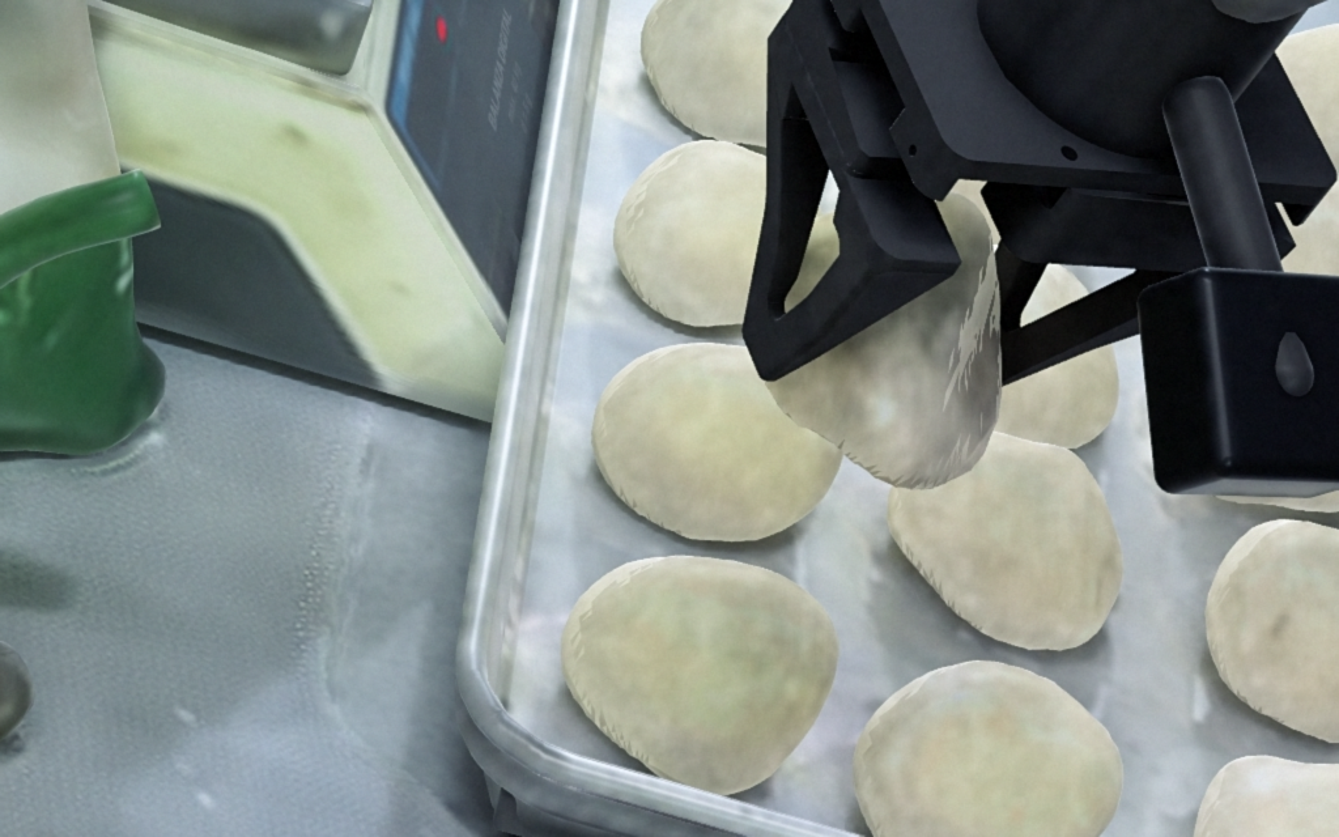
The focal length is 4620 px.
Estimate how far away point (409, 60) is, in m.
1.265
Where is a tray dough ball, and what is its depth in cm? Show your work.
Location: (1007, 546)
Edge pixels: (936, 591), (1106, 501)
Apparent span = sqrt((1106 - 936)^2 + (591 - 501)^2) = 192 px
Real span ≈ 5.2 cm
Depth = focal length * real span / apparent span = 4620 * 5.2 / 192 = 125.1 cm
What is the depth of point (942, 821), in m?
1.154
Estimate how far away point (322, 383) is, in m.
1.276
